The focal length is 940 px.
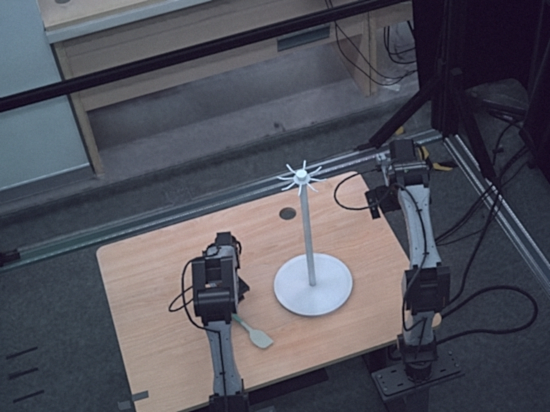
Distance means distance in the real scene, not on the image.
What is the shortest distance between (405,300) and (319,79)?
88.81 inches

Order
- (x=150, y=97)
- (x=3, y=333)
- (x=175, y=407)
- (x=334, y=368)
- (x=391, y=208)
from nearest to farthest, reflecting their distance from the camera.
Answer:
1. (x=391, y=208)
2. (x=175, y=407)
3. (x=334, y=368)
4. (x=3, y=333)
5. (x=150, y=97)

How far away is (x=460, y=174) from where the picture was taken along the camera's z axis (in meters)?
3.543

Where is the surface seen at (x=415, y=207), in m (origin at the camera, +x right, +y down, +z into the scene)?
(0.289, 0.004, 1.934)

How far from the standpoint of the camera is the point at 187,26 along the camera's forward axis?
335.7 centimetres

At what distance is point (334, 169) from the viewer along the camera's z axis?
3589 mm

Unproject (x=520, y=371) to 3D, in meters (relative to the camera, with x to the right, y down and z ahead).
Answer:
(0.771, 0.521, 2.946)

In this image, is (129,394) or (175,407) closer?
(175,407)

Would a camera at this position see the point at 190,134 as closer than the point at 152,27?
No

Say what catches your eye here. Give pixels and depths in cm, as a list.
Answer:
- teal spatula [258, 335]: 238.1 cm
- white hook stand [306, 275]: 249.6 cm

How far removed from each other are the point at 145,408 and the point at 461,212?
1580 mm

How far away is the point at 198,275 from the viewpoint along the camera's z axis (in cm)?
200.2

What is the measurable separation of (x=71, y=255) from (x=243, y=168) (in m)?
0.739

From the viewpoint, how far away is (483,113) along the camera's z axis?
3.757 m

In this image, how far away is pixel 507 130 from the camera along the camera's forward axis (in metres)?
3.679

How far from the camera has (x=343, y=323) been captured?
239.3 centimetres

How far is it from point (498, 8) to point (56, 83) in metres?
1.636

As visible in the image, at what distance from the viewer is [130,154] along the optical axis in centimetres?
378.8
